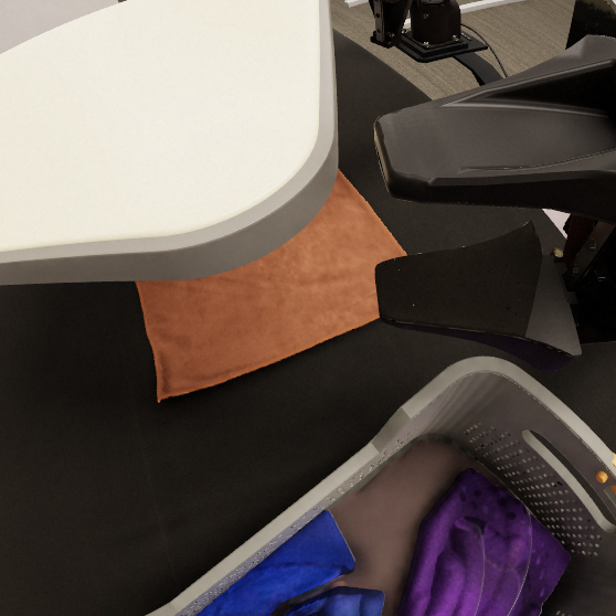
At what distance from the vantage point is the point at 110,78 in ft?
0.491

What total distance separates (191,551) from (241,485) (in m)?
0.094

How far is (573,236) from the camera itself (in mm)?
138

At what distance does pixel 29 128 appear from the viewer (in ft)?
0.468

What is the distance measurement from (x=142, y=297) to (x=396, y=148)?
0.495 metres

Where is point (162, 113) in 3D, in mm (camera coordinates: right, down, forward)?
(-48, -71, 127)

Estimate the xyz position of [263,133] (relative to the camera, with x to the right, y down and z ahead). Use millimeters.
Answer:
(-11, -52, 113)

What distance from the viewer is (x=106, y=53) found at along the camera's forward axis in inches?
6.62

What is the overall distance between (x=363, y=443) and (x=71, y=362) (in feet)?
1.308

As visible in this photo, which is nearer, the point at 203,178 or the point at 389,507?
the point at 203,178

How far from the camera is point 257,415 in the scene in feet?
1.403

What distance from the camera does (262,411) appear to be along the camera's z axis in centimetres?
42.9

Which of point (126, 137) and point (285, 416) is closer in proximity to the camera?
point (126, 137)

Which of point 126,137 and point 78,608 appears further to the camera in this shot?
point 78,608

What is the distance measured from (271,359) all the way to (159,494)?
0.199 meters

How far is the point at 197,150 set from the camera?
11.3cm

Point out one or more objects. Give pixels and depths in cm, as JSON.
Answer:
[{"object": "grey laundry basket", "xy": [497, 396], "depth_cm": 24.9}, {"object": "box lid", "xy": [211, 77], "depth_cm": 13.4}, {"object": "purple towel", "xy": [488, 559], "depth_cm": 25.9}]

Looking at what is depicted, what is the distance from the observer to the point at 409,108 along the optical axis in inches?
3.31
